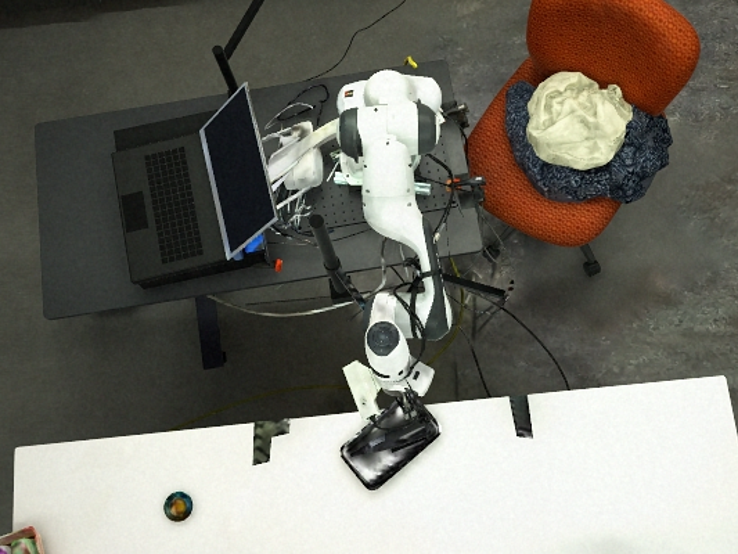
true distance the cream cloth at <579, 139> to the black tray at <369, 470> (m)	1.14
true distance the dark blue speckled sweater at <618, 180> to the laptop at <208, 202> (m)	1.18
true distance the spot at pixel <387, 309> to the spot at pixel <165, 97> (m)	2.00
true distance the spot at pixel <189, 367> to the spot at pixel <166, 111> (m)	0.96
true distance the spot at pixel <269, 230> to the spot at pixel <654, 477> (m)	1.21
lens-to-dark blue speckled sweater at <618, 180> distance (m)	2.77
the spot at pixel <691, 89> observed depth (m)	3.51
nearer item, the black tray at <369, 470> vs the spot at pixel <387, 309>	spot at pixel <387, 309>
